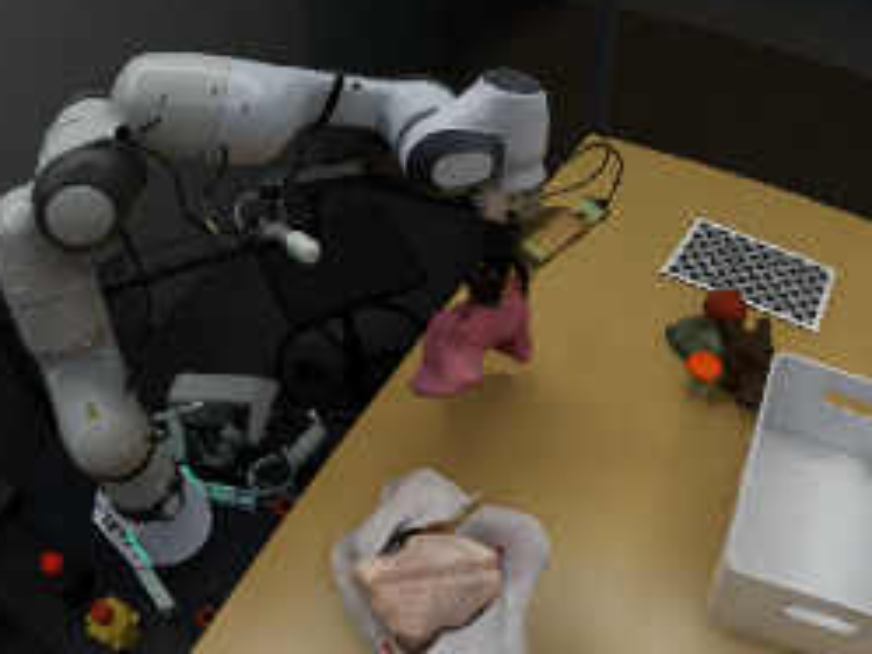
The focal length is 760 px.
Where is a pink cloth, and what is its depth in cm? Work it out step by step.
Location: (457, 358)
Opposite edges: (420, 364), (528, 316)
Size in the image = √((528 - 420)² + (364 - 316)²) = 118 px
True size ≈ 16.5 cm
Distance from the camera = focal length × true size / size in the image = 760 × 16.5 / 118 = 106.3 cm
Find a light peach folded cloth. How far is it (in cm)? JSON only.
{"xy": [397, 585], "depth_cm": 84.4}
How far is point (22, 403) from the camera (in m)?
1.288
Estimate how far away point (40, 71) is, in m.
1.727
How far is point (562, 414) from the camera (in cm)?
117.4
